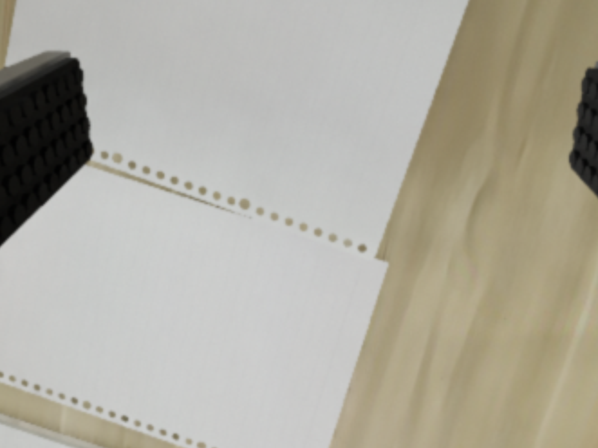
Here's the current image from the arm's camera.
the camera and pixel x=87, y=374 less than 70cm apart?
yes

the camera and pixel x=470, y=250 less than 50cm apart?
yes

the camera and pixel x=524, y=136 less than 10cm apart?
no

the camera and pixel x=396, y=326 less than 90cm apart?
yes

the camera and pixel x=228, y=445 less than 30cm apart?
no

